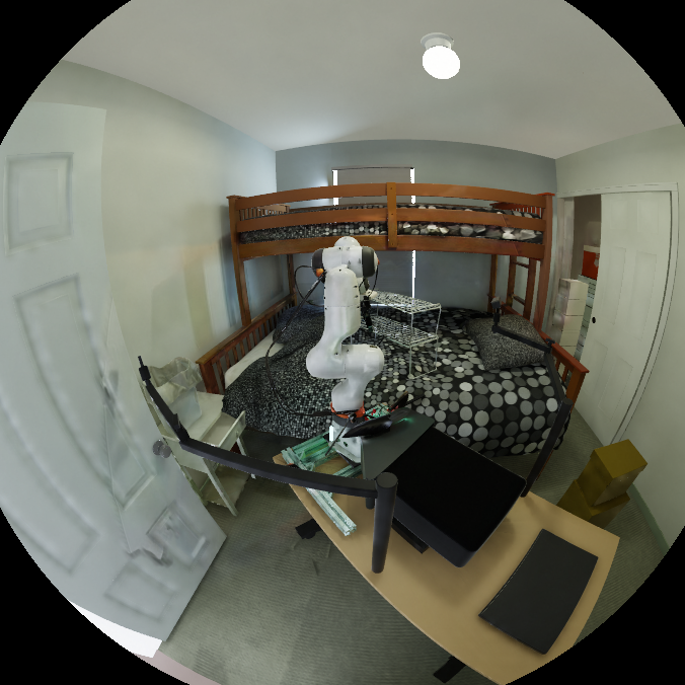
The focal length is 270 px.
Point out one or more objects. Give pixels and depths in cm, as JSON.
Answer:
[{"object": "dark grey slab", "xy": [552, 552], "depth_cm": 43.3}, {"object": "white wire shelf rack", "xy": [391, 294], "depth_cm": 169.5}]

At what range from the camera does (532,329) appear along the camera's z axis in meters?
1.414

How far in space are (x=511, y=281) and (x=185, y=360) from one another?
2.518m

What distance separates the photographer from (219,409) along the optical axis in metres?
1.290

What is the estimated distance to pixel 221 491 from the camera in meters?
1.233

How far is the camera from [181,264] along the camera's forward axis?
4.278 feet

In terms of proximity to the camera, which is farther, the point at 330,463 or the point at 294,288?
the point at 294,288

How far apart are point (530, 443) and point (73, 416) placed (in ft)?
6.395

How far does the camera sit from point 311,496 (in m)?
0.804

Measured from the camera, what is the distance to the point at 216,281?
1658 millimetres

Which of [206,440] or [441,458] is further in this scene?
[206,440]

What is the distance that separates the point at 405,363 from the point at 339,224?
90.5 centimetres

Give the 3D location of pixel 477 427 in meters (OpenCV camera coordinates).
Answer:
(0.666, 0.428, 1.181)

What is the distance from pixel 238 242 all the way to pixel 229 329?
2.072ft

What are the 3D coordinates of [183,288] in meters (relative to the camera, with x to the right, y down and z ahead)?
(-0.913, -0.299, 1.345)

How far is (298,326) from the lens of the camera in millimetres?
1942

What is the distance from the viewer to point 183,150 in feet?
3.590
